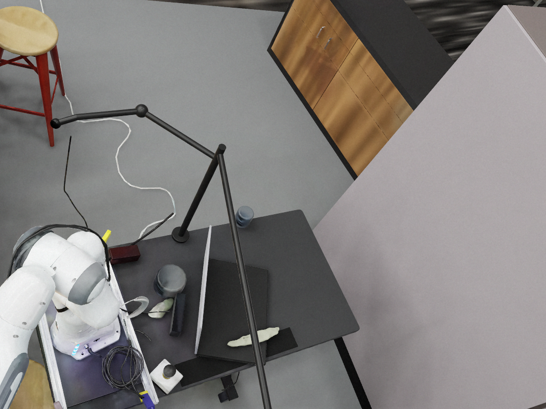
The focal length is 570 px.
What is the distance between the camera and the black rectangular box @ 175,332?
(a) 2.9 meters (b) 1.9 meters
b
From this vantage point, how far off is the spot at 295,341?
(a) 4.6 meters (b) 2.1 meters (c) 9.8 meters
b
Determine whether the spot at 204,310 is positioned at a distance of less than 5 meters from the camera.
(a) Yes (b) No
a
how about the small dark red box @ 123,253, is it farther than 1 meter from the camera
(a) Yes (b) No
a
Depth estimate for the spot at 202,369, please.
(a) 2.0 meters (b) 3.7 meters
a
